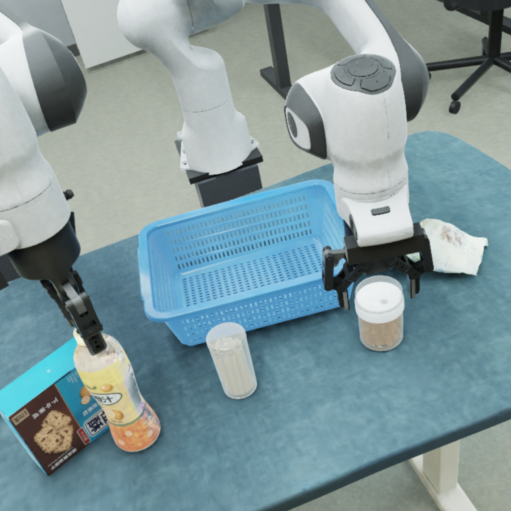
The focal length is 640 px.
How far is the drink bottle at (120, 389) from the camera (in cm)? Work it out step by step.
True span ≈ 5.7 cm
Edge pixels: (97, 402), (136, 382)
Span in the image = √((136 − 97)² + (402 − 382)²) = 44 px
Depth = focal length × true span ÷ span in the image = 640 × 5.7 ÷ 44 = 82.9 cm
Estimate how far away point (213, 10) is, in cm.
120.1
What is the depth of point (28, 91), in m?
0.646
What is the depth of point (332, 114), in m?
0.703
